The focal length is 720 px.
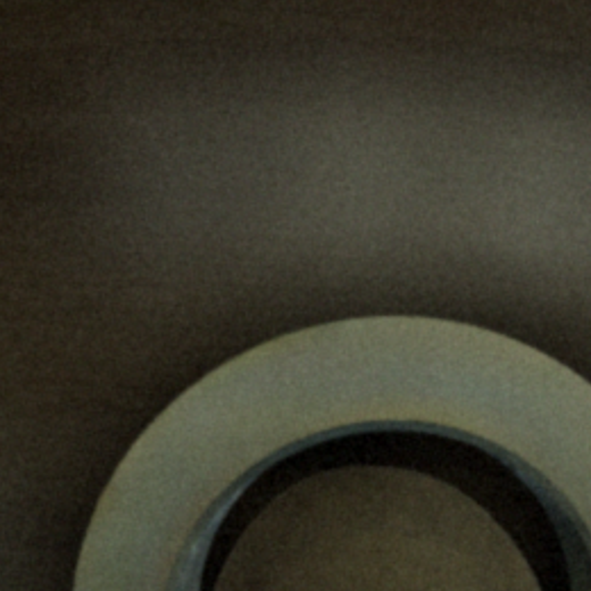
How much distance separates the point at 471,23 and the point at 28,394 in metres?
0.12

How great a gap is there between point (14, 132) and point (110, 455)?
76 mm

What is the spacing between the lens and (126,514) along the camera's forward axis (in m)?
0.12

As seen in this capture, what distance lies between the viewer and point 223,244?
0.15 m

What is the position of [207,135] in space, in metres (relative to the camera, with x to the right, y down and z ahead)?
(-0.019, -0.034, 0.150)

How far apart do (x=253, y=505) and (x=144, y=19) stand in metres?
0.11

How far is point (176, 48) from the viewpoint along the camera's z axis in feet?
0.51

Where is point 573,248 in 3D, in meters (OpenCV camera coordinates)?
(0.056, -0.011, 0.138)

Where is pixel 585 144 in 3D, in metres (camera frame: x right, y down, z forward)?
(0.059, -0.034, 0.141)

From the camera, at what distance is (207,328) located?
144 mm

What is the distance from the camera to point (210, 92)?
151 mm

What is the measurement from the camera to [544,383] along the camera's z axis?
0.365ft

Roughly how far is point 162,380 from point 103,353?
1.4 cm

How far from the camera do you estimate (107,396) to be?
0.473 ft

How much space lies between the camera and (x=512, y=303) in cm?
13.8

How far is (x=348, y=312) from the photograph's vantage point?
14.1 centimetres
